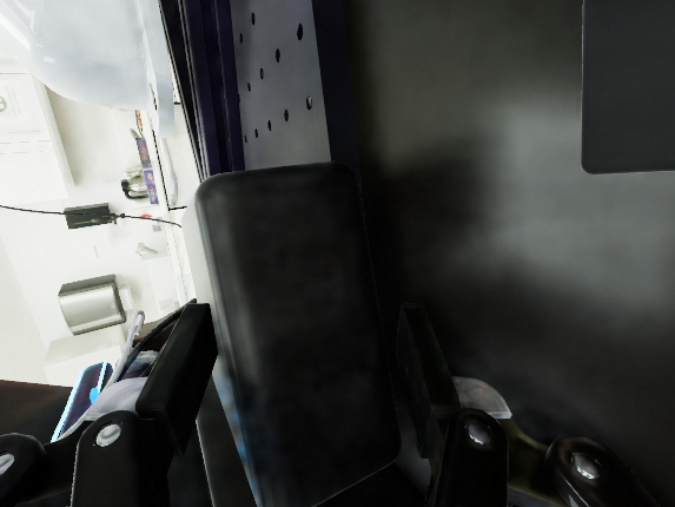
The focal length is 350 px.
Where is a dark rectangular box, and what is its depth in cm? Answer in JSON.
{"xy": [272, 356], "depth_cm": 9.3}
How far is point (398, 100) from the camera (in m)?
0.109
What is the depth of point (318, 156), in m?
0.139
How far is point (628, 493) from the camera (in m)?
0.061
